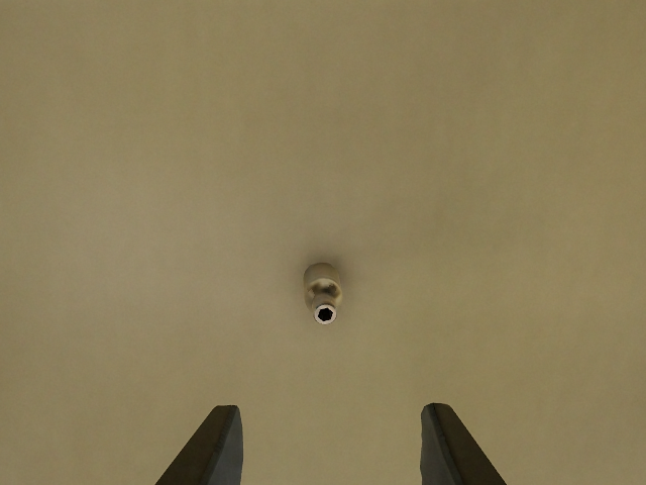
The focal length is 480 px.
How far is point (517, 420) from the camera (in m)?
0.185
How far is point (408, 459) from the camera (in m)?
0.187
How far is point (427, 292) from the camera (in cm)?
16.1
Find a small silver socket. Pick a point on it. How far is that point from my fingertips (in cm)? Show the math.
Where the fingertips would meet: pixel (331, 422), depth ~ 10.0 cm
Small silver socket: pixel (328, 288), depth ~ 14.0 cm
Forward = object depth - fingertip depth = 14.0 - 10.0 = 4.0 cm
Right of the fingertips ~ 0.0 cm
Down from the fingertips ~ -2.4 cm
Total distance = sqrt(forward**2 + right**2 + down**2) = sqrt(4.0**2 + 0.0**2 + (-2.4)**2) = 4.7 cm
